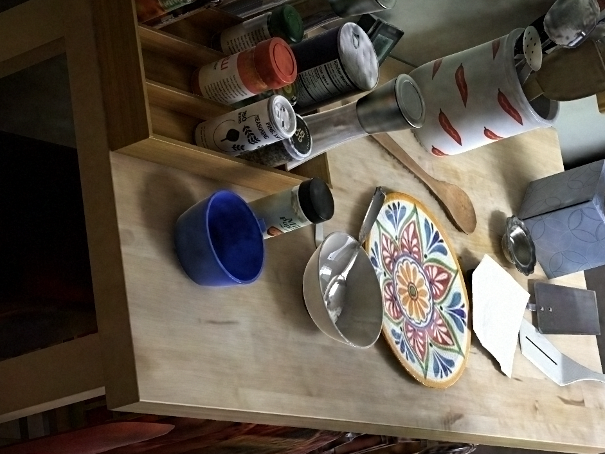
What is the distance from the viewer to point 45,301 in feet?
7.465

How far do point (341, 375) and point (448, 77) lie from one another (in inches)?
20.18

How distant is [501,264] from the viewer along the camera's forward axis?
2.667m

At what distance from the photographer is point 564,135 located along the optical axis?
3047mm

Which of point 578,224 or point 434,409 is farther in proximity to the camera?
point 578,224

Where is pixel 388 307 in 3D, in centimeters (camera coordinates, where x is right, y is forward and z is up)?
(11.1, 233.0, -10.4)

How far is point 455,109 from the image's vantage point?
8.193 ft

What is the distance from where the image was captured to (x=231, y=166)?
2.049 m

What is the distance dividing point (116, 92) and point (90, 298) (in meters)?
0.465

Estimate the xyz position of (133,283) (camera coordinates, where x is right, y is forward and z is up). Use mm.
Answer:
(-178, 1907, -60)

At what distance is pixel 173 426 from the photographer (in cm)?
215.7

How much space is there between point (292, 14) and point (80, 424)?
0.788 metres

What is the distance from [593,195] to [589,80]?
12.89 inches

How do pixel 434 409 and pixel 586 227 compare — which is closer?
pixel 434 409

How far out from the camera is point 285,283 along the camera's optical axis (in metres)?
2.156

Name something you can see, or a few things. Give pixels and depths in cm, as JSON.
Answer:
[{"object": "blue tissue box", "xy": [568, 227], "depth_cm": 272.1}, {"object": "blue container", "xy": [234, 254], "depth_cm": 205.0}, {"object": "slotted spoon", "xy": [533, 38], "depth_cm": 235.8}, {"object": "spice jar", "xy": [222, 82], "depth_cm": 205.9}]

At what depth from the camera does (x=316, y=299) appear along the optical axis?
6.976ft

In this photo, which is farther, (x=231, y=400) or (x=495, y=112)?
(x=495, y=112)
